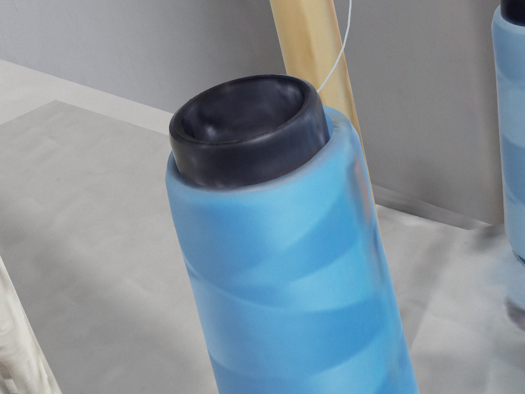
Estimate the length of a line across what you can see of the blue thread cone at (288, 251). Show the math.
True size: about 4.4 cm
Edges: (188, 276), (379, 230)
Size in pixels = sqrt((379 - 188)^2 + (276 - 230)^2) = 196 px
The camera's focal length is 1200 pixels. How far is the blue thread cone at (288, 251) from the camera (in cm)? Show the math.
Distance = focal length * true size / size in pixels = 1200 * 4.4 / 196 = 26.9 cm
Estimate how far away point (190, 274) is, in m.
0.269
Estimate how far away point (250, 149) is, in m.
0.244
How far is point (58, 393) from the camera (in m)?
0.259
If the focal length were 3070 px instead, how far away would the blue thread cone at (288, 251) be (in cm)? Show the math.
Distance = focal length * true size / size in pixels = 3070 * 4.4 / 196 = 68.9 cm
